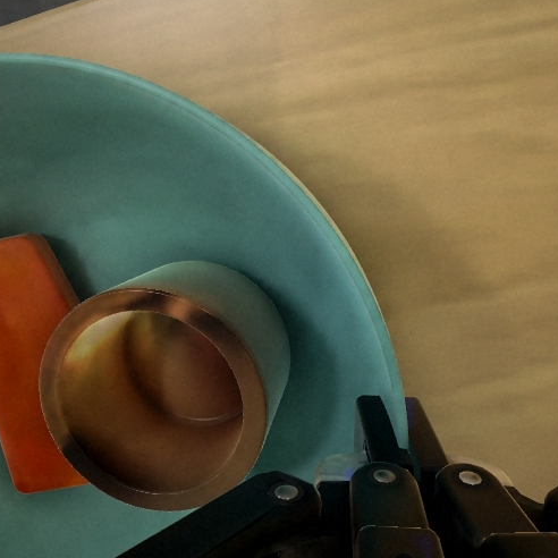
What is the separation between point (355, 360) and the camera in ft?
0.609

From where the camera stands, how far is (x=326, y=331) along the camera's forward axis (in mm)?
198

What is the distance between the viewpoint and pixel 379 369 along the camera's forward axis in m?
0.159

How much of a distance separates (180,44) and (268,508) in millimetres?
139

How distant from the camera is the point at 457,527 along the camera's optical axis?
0.112 m

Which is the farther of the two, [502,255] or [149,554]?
[502,255]

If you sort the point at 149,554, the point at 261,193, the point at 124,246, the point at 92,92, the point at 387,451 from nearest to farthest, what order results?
the point at 149,554 < the point at 387,451 < the point at 92,92 < the point at 261,193 < the point at 124,246

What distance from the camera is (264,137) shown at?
0.652 ft

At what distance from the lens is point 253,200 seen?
191mm

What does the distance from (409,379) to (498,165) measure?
0.069 meters

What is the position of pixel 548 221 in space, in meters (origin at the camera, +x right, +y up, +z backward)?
(0.075, 0.016, -0.188)

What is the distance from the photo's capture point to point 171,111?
15.7 centimetres

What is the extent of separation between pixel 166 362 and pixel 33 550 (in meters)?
0.077

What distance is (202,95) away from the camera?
0.199m

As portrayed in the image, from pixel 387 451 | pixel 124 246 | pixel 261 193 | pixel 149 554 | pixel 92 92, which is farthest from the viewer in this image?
pixel 124 246

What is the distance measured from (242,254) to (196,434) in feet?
0.188

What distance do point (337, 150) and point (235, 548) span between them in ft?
0.406

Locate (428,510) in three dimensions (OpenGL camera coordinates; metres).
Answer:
(0.029, -0.045, -0.130)

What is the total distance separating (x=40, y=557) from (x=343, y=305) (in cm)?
13.1

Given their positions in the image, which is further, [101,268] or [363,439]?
[101,268]

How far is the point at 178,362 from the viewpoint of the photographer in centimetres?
21.1

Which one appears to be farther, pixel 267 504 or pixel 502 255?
pixel 502 255

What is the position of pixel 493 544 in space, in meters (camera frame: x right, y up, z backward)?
(0.031, -0.039, -0.098)
